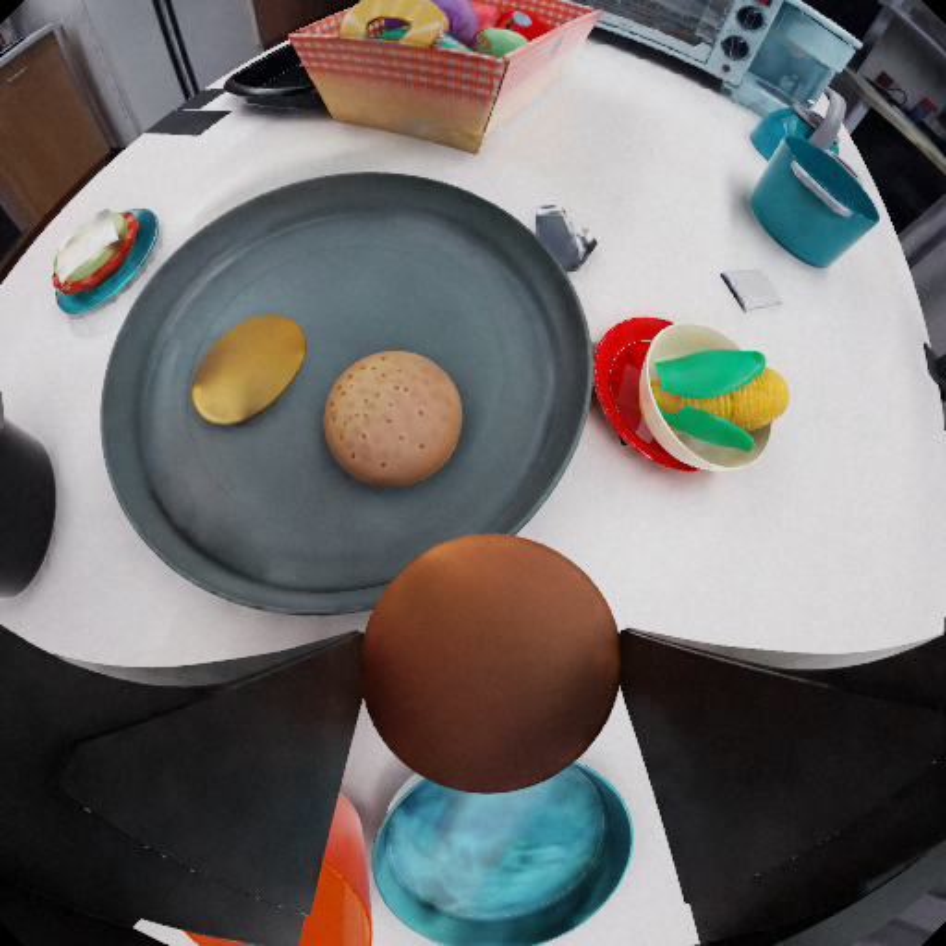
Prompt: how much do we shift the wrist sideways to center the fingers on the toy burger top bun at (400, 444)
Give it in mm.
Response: Just about 35 millimeters left.

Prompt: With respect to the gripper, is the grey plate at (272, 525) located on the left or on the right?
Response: I'd say left.

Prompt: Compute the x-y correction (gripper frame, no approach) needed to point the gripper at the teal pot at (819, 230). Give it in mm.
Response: Shift 290 millimeters right and 143 millimeters up.

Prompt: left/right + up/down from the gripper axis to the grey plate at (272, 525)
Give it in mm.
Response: Move the gripper 97 millimeters left and 24 millimeters down.

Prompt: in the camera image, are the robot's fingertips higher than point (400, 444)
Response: No.

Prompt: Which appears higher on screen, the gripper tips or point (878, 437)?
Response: In the image, point (878, 437) appears higher than the gripper tips.

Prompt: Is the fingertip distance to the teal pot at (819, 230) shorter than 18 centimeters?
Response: No

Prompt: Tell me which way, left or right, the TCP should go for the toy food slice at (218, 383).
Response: I'd say left.

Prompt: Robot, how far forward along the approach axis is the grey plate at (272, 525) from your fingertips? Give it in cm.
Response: 8.2 centimeters in the pointing direction.

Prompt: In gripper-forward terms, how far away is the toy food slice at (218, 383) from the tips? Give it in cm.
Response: 12.9 centimeters more.

